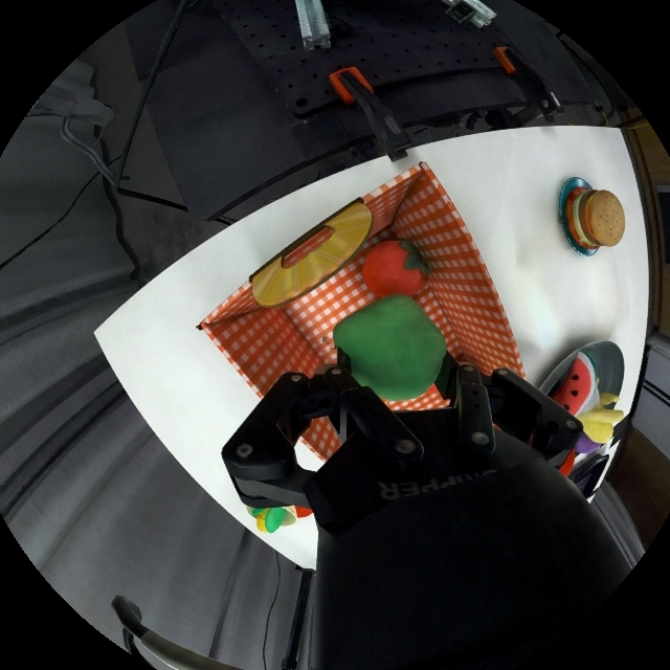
Out of the green plush toy at (x=397, y=358) and the point at (x=411, y=219), closest to the camera is the green plush toy at (x=397, y=358).
The picture puts the toy hamburger at (x=607, y=230) at a depth of 0.151 metres.
The range from the camera to the watermelon slice plush toy at (x=575, y=391) is 0.223 metres.
The point at (x=292, y=104) sits 0.171 metres from the camera.
The point at (x=451, y=166) and the point at (x=235, y=362) differ in depth, and the closer of them is the point at (x=235, y=362).
